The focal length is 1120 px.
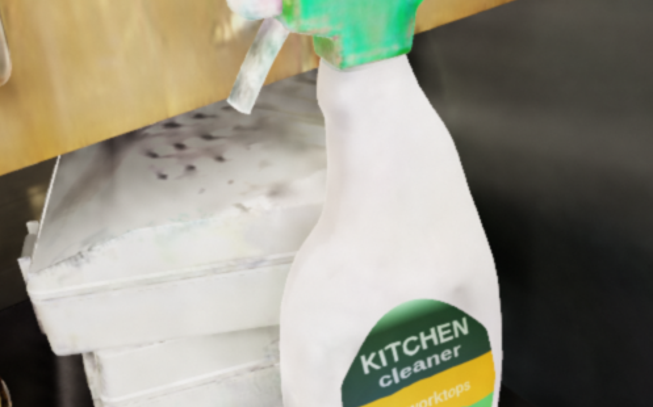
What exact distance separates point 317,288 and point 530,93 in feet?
0.806

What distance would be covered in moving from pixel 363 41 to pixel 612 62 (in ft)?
0.685

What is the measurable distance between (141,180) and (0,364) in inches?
7.03

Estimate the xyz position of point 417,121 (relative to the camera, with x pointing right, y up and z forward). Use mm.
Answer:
(37, 33, 455)

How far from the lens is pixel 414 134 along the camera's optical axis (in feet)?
1.494

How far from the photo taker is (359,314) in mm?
469

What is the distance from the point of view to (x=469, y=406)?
1.668ft

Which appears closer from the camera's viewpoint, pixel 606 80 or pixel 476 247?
pixel 476 247

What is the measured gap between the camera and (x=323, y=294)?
18.38 inches

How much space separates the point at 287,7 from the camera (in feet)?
1.345

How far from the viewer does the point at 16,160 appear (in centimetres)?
46.0

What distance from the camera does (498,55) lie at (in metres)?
0.669

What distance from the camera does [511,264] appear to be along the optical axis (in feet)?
2.398

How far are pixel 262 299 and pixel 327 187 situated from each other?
0.103m

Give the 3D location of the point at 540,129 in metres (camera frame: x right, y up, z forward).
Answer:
(0.126, 0.044, 0.658)

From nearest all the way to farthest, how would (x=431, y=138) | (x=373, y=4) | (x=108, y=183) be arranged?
(x=373, y=4) → (x=431, y=138) → (x=108, y=183)
